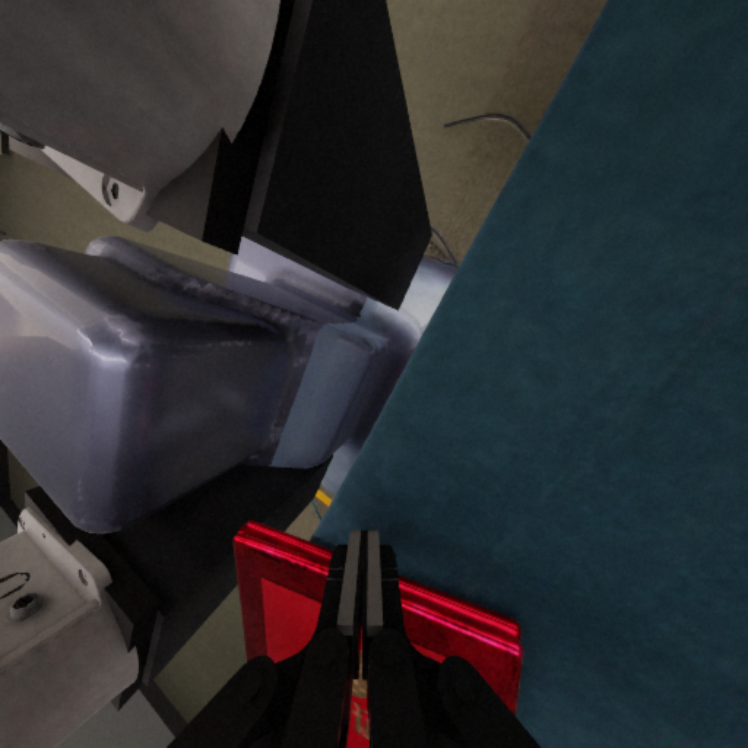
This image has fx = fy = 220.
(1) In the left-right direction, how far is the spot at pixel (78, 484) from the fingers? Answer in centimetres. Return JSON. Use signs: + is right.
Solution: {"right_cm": -21.9}
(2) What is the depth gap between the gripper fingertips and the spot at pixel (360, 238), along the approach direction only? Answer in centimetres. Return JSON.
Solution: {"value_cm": 13.8}
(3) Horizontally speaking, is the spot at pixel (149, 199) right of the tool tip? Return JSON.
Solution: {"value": false}
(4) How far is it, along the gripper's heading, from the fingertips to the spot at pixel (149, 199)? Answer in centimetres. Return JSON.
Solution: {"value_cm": 4.2}
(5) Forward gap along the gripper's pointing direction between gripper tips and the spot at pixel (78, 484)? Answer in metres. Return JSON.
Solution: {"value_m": 0.067}
